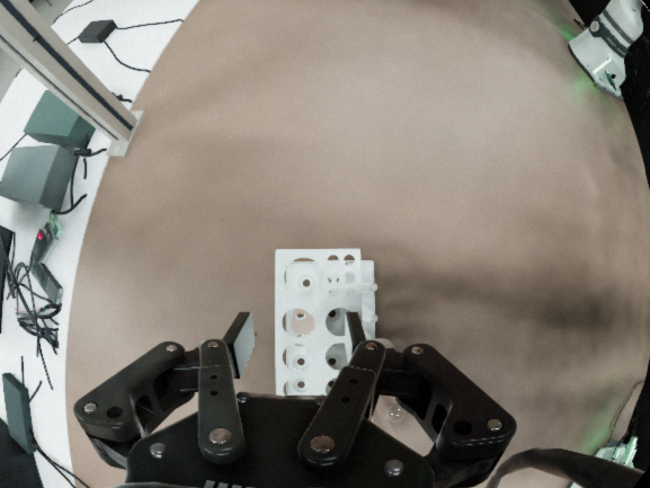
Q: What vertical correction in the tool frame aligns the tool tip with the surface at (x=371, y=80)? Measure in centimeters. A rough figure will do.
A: up 25 cm
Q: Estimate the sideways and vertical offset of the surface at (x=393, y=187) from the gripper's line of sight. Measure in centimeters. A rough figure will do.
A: right 10 cm, up 8 cm
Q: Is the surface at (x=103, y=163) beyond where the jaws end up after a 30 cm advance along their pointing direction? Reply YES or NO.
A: NO
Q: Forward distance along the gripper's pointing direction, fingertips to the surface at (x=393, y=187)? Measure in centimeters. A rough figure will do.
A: 20 cm
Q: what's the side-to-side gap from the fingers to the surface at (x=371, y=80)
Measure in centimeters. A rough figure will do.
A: right 9 cm
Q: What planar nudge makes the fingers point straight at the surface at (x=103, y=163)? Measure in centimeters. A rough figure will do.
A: left 34 cm, up 13 cm
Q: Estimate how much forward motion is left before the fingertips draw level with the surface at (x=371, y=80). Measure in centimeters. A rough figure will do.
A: 26 cm
